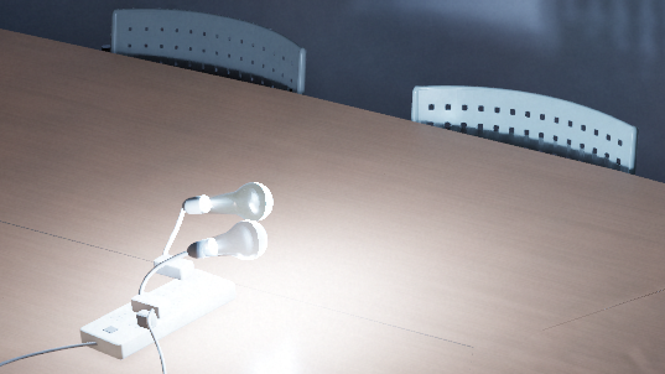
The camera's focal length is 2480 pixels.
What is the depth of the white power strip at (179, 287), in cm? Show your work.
Actual span ≈ 37.9 cm
Opposite edges: (120, 360), (263, 184)
Span in pixels = √((263 - 120)² + (360 - 184)²) = 227 px
Depth = focal length · actual span / span in pixels = 2480 · 37.9 / 227 = 414.1 cm
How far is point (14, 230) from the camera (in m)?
4.52
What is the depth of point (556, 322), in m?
4.13
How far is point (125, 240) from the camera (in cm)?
446.8
